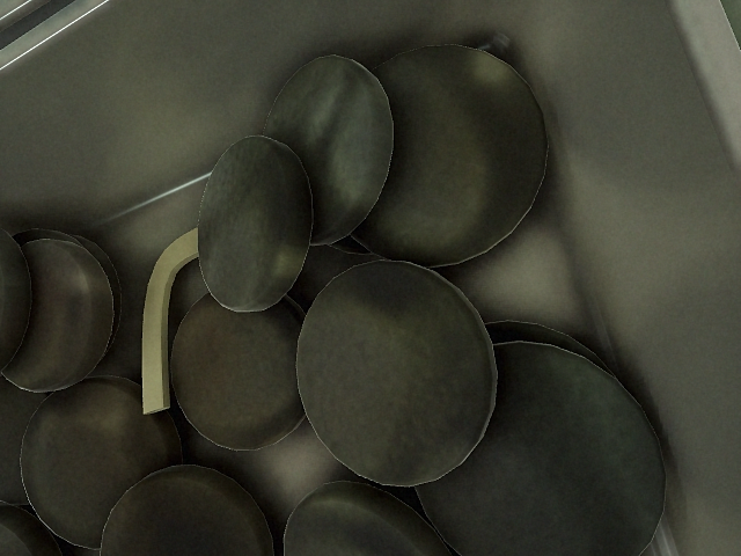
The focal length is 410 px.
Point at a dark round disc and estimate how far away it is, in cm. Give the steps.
Pixel: (52, 330)
Edge pixels: (50, 391), (72, 242)
Size in pixels = sqrt((72 - 50)**2 + (391 - 242)**2) = 151 px
True size ~ 4.3 cm
Distance from the camera = focal length * true size / size in pixels = 410 * 4.3 / 151 = 11.7 cm
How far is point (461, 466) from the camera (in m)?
0.090
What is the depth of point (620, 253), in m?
0.080
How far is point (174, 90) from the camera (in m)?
0.102
